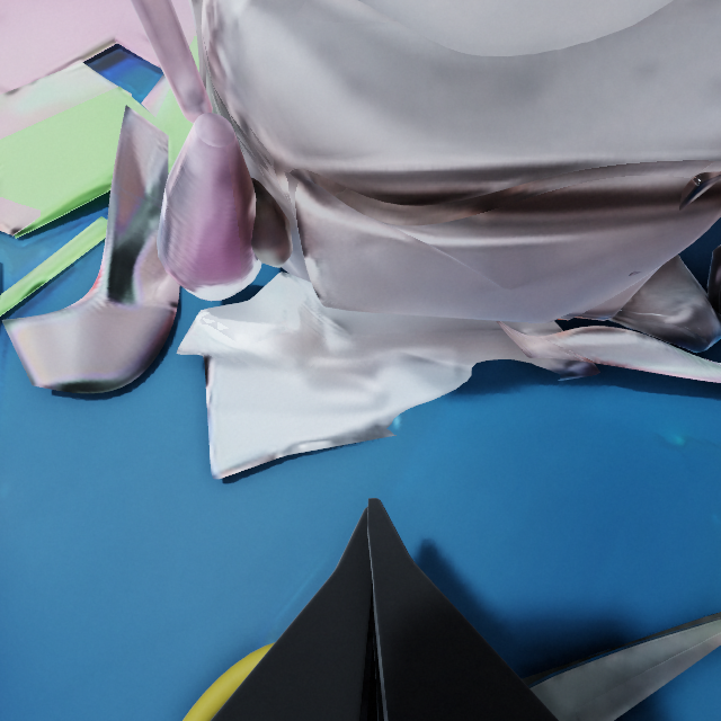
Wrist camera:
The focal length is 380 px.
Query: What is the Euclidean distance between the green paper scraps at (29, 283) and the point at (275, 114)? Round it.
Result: about 23 centimeters
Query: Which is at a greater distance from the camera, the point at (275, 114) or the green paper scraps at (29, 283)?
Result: the green paper scraps at (29, 283)
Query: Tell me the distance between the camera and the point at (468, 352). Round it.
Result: about 19 centimeters
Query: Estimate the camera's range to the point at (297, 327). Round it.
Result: about 17 centimeters
